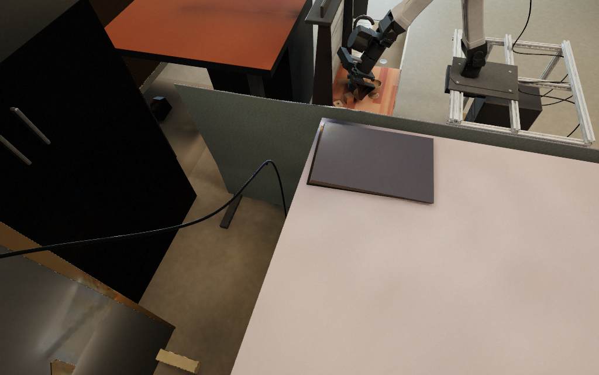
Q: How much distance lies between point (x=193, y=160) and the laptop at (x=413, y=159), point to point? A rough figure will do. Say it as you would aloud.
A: one hundred thirty-two centimetres
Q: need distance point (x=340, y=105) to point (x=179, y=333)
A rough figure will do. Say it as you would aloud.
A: one hundred nine centimetres
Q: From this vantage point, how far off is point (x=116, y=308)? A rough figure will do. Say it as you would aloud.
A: ninety-eight centimetres
